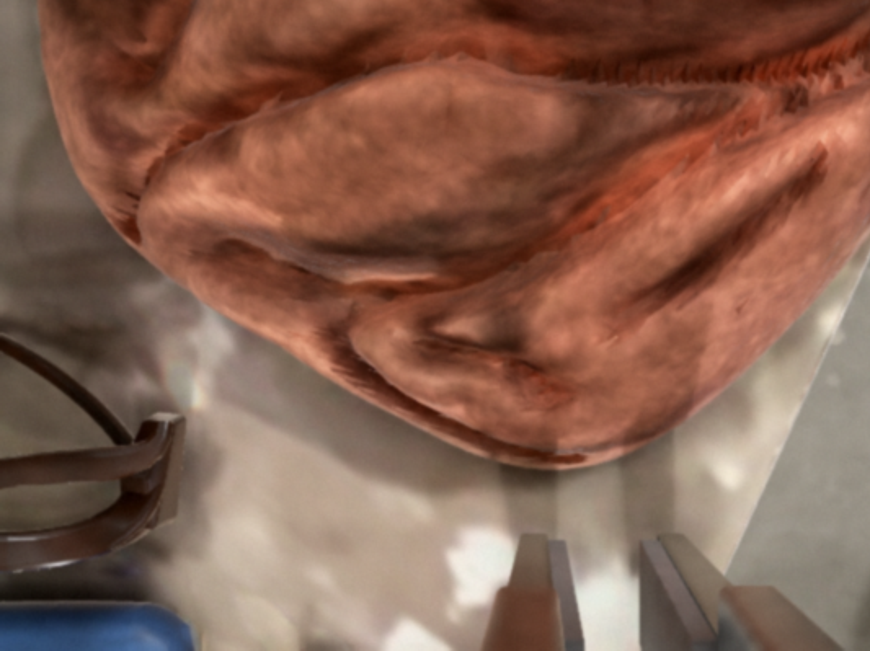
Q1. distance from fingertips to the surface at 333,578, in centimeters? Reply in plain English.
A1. The surface at 333,578 lies roughly 4.9 cm from the fingertips.

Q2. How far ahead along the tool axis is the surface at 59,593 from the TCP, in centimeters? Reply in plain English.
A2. Along where the gripper points, the separation between its tips and the surface at 59,593 is 2.2 cm.

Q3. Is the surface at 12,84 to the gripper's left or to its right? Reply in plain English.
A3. Aligning the TCP with the surface at 12,84 requires a shift to the left.

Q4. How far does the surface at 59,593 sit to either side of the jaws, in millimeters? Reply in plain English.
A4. I need to move sideways to line up with the surface at 59,593, and the move is 100 mm left.

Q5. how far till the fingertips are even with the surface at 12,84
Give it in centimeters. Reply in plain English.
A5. Along the tool axis, the surface at 12,84 sits beyond the tool tip by 2.3 cm.

